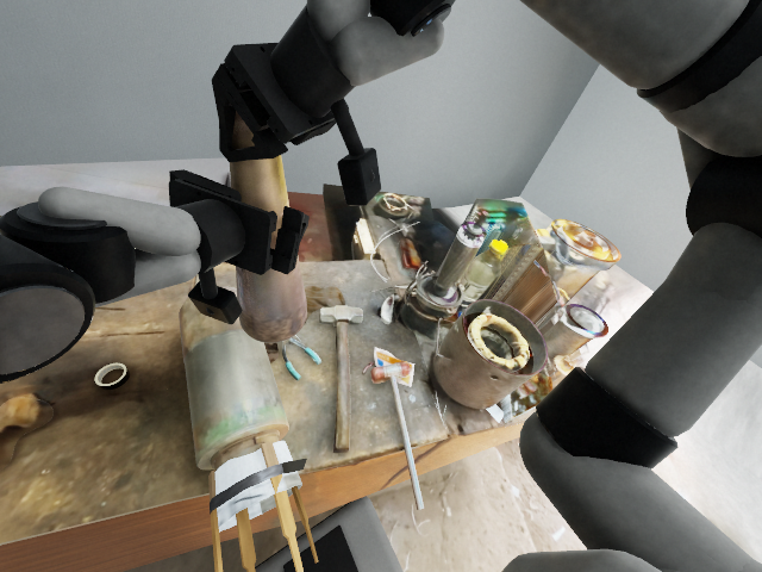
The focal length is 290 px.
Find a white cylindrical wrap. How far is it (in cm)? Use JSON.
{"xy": [241, 504], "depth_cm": 37.0}
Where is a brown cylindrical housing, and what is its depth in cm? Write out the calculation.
Position in the image: (512, 356)
Edge pixels: (465, 309), (519, 416)
Apparent size = sqrt((519 - 465)^2 + (416 - 309)^2) = 120 px
True size ≈ 26.2 cm
Depth = focal length * true size / apparent size = 290 * 26.2 / 120 = 63.3 cm
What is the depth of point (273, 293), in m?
0.39
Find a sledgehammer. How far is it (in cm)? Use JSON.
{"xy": [332, 317], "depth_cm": 69.5}
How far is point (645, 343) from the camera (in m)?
0.23
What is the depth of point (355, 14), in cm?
19.7
